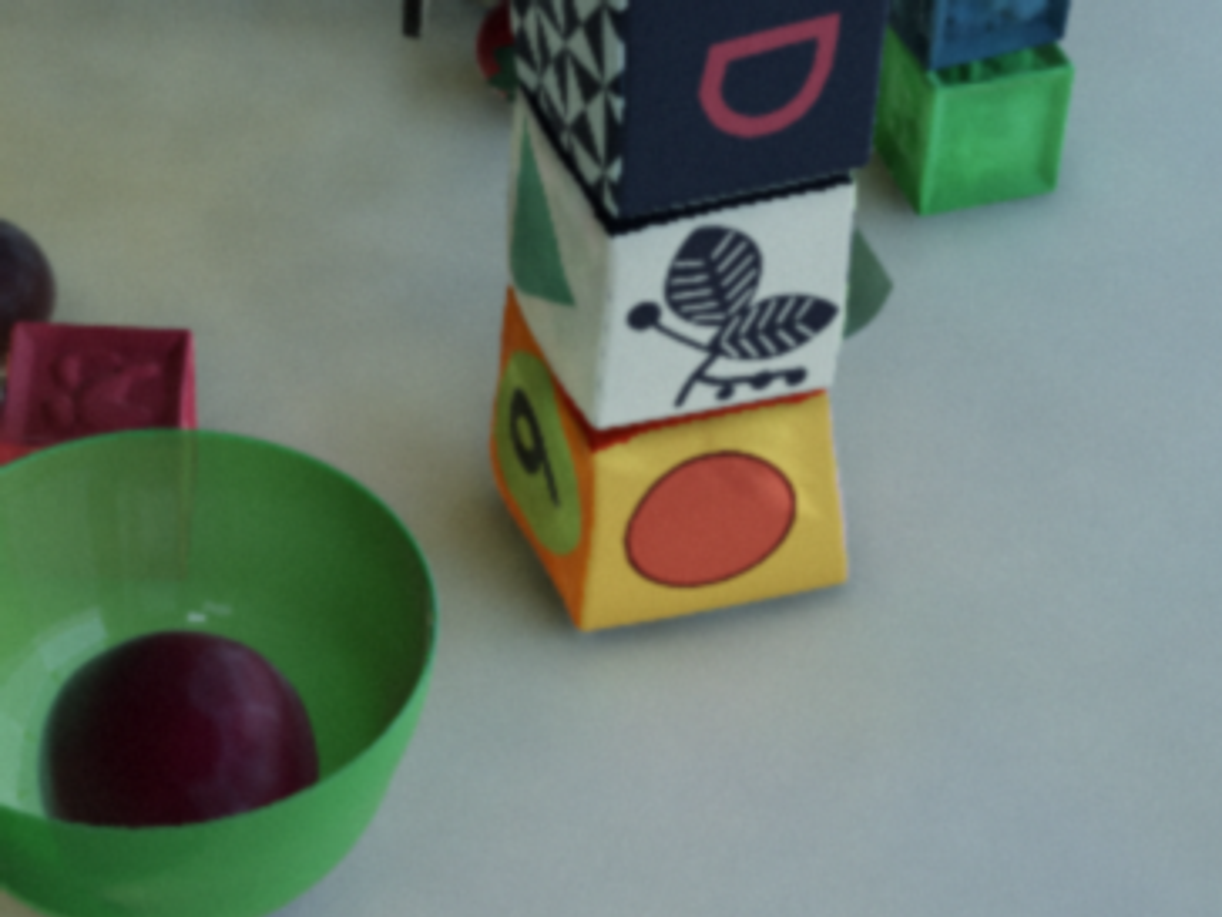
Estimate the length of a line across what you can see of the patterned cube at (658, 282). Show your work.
True size ≈ 10.4 cm
Endpoints: (507, 242), (852, 334)
Size in the image = sqrt((852 - 507)^2 + (334 - 242)^2) = 357 px
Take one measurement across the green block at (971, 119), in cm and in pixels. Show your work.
True size ≈ 5.4 cm
Endpoints: (963, 207), (977, 60)
Size in the image = sqrt((977 - 963)^2 + (207 - 60)^2) = 148 px
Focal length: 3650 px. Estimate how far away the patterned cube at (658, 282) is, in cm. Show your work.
Depth = focal length * true size / size in the image = 3650 * 10.4 / 357 = 106.3 cm
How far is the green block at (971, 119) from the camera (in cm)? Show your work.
Depth = focal length * true size / size in the image = 3650 * 5.4 / 148 = 133.2 cm
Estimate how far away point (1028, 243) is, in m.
1.269
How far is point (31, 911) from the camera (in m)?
1.015
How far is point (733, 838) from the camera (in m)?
1.057
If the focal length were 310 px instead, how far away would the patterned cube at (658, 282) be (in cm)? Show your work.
Depth = focal length * true size / size in the image = 310 * 10.4 / 357 = 9.0 cm
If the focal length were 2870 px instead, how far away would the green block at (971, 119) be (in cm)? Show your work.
Depth = focal length * true size / size in the image = 2870 * 5.4 / 148 = 104.7 cm
